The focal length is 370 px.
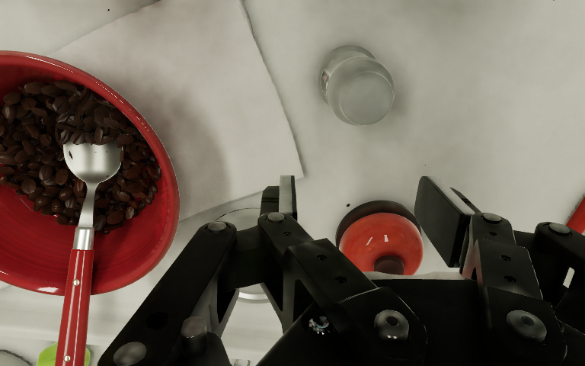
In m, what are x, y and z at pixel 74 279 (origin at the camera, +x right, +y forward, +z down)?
(-0.147, 0.250, 0.065)

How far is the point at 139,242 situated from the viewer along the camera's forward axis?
0.271 metres

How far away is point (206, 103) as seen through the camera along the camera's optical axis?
0.261 meters

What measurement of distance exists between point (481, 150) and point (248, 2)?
0.659ft

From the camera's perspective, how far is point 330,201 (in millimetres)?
301

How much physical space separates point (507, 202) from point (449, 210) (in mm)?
207

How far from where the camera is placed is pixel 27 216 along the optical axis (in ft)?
0.917

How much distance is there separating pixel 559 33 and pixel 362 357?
279 millimetres

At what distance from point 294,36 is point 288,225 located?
0.561ft

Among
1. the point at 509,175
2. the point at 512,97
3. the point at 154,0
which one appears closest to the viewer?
the point at 154,0

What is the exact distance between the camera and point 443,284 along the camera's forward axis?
9.4cm

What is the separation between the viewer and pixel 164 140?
27.2 cm

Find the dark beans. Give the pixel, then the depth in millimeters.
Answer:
[133, 169], 263 millimeters

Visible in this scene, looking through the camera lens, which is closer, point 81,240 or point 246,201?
point 81,240

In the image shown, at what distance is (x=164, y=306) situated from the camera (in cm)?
8.3

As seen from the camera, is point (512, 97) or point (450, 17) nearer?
point (450, 17)

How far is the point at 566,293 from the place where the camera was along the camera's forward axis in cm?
10.9

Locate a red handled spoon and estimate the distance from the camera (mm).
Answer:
(69, 350), 246 mm

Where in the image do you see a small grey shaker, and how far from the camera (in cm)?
[366,97], 19.4 cm

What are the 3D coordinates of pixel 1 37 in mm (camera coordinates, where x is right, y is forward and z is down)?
(-191, 244, -95)
